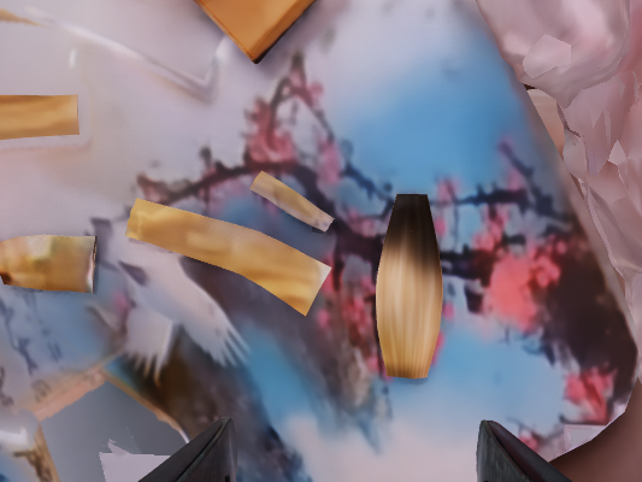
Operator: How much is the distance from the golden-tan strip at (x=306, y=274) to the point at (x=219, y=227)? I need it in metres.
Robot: 0.050 metres
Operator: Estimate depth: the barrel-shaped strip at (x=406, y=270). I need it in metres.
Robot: 0.182 metres
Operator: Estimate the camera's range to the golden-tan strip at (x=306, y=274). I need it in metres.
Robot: 0.189 metres
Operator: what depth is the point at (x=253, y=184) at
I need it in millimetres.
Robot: 187 millimetres
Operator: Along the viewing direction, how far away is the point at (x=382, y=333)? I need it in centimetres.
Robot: 18.6 centimetres
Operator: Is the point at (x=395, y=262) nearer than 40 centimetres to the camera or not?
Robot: Yes
